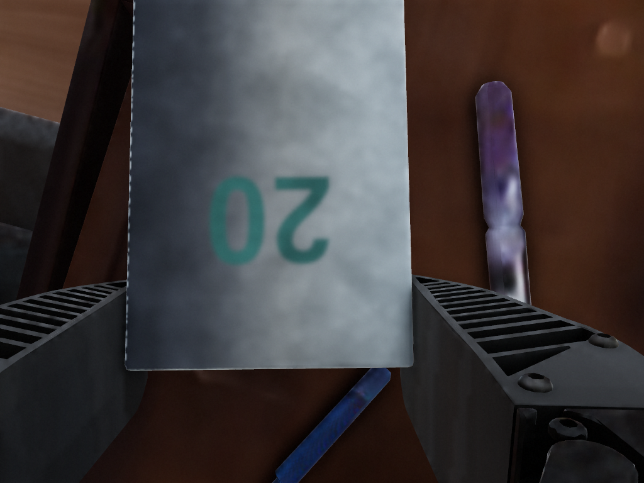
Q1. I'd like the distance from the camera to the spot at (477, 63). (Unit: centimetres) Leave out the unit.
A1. 22

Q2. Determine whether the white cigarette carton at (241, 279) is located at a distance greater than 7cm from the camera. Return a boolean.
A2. true

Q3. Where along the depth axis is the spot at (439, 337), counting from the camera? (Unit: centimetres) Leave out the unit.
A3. 9

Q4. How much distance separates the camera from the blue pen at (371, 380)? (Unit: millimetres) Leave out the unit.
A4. 202

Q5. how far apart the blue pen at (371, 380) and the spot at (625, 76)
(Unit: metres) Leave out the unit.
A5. 0.15

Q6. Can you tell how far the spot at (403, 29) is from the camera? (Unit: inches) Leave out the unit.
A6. 5

